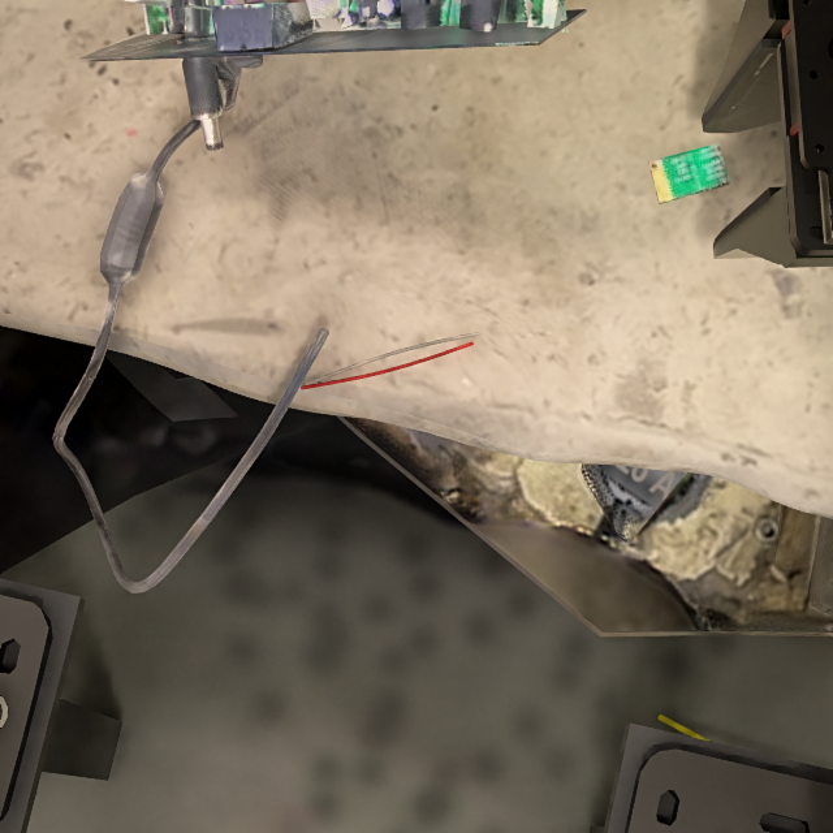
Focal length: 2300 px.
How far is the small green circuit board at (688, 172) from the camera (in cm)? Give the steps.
True size ≈ 2.4 cm
Edge pixels: (653, 182), (724, 164)
Size in pixels = sqrt((724 - 653)^2 + (182 - 164)^2) = 73 px
Depth = focal length * true size / size in pixels = 2300 * 2.4 / 73 = 75.6 cm
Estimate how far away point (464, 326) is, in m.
0.72
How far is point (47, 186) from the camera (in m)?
0.73
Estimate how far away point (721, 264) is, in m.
0.73
